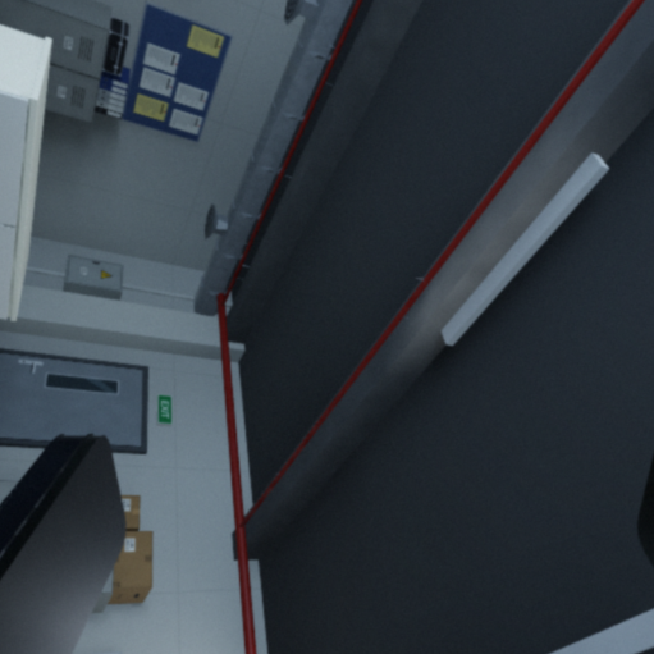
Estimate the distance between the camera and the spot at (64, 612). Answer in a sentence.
The depth is 8 cm.

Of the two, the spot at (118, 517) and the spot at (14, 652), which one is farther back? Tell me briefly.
The spot at (118, 517), I'd say.

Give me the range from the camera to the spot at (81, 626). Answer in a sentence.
It's 8 cm away.

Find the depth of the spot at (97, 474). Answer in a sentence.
It's about 9 cm away.

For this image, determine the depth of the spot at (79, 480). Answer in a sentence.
Its depth is about 8 cm.

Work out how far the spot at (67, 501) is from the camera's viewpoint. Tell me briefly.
Around 8 cm.

